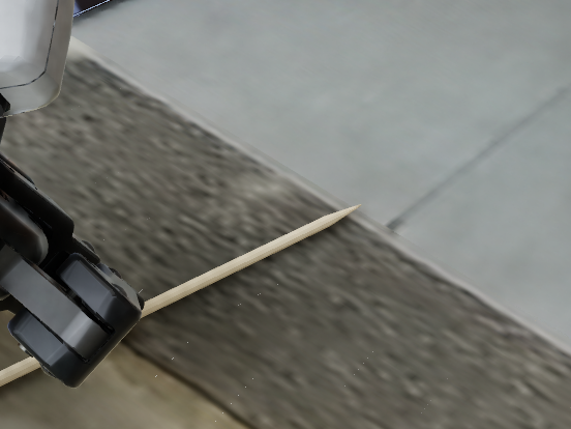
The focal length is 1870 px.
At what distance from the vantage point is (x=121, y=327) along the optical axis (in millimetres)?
470

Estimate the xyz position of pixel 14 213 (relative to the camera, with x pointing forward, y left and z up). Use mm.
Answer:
(467, 68, 0)

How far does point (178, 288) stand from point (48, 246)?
100mm

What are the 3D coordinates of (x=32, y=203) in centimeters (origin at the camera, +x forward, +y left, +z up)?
(49.3, 6.7, 0.3)

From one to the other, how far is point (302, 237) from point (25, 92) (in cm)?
25.3

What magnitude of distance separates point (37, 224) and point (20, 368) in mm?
72

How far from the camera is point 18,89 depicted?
372 millimetres

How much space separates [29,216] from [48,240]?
11 millimetres

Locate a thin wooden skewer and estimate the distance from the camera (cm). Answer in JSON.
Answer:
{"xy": [209, 277], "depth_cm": 59.7}

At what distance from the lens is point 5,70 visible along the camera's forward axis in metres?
0.365

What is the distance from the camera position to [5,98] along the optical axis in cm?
37.7

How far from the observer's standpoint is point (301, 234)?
61.7cm

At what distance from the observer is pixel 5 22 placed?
1.199ft

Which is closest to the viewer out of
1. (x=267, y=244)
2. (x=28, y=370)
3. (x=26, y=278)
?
(x=26, y=278)

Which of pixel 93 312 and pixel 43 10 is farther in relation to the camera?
pixel 93 312

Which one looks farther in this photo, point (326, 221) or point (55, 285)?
point (326, 221)

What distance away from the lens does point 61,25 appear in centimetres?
37.5

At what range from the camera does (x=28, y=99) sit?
1.232 feet
